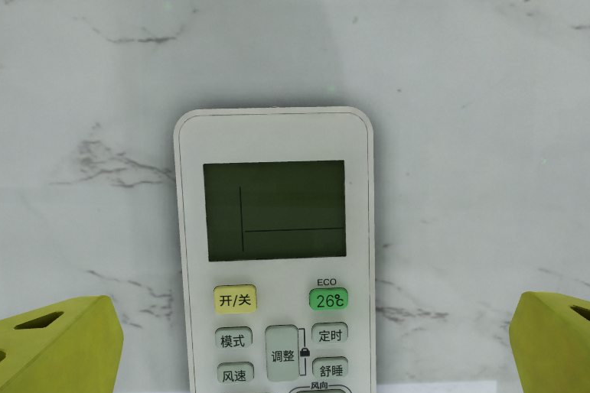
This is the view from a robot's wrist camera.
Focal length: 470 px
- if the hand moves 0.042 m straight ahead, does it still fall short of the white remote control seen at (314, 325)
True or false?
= false
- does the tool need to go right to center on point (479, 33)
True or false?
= true
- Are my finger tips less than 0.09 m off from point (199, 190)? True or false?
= true
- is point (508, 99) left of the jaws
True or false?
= false
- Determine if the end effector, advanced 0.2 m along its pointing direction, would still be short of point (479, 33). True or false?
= false
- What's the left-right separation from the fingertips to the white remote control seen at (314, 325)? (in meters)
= 0.001 to the left
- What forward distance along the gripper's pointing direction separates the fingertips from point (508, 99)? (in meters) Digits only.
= 0.070
